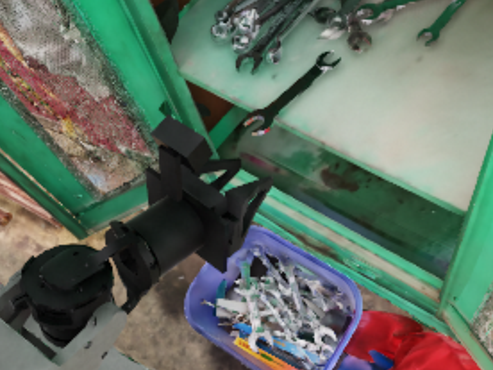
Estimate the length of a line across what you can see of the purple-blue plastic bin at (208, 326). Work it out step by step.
Actual size ≈ 30.4 cm
Edges: (203, 267), (342, 350)
Apparent size = √((342 − 203)² + (350 − 267)²) = 162 px
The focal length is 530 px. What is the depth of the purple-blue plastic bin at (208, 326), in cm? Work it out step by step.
Distance from the camera = focal length × actual size ÷ apparent size = 530 × 30.4 ÷ 162 = 99.5 cm
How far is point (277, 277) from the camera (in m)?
1.014
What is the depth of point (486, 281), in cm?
61.1
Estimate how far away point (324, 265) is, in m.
0.936
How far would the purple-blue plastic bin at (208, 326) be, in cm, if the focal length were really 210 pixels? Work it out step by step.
Distance from the camera = focal length × actual size ÷ apparent size = 210 × 30.4 ÷ 162 = 39.4 cm
